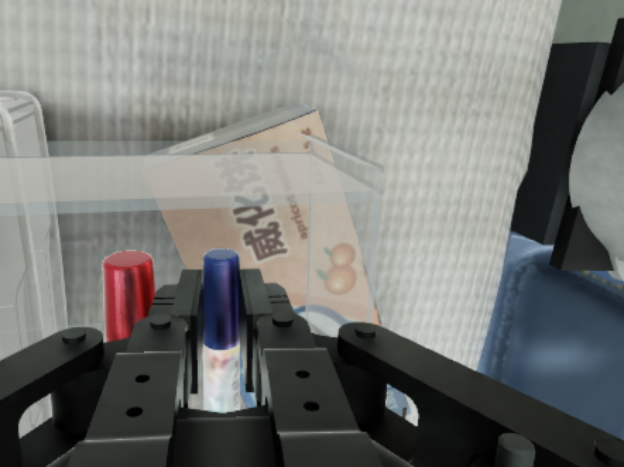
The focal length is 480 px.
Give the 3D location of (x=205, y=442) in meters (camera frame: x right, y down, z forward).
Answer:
(-0.017, 0.033, 0.075)

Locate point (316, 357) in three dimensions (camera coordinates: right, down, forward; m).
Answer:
(0.000, 0.023, 0.091)

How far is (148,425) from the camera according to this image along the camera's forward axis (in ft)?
0.226

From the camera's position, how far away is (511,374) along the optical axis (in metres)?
0.591

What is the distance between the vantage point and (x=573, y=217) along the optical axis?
365 mm

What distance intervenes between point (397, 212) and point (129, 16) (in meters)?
0.202

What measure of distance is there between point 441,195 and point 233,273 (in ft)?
0.710

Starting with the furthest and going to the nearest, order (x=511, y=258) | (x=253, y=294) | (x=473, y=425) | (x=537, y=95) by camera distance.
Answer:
(x=511, y=258) > (x=537, y=95) > (x=253, y=294) > (x=473, y=425)

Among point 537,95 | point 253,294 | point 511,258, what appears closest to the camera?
point 253,294

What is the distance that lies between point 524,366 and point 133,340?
55.3cm

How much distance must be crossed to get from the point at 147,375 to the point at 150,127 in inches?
8.26

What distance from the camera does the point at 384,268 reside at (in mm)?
342

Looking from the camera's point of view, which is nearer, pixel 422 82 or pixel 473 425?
pixel 473 425

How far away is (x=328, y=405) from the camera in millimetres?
77

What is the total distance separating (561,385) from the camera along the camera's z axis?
0.525 metres

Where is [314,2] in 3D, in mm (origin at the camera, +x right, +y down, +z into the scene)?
(0, -130, 268)

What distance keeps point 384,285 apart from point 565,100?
17.9cm

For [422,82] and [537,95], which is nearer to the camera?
[422,82]

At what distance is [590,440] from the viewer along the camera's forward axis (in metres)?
0.083

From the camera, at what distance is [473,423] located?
0.089 m

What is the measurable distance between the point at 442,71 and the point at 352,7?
0.230ft

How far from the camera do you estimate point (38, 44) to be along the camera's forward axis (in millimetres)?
231

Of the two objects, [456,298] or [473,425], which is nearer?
[473,425]
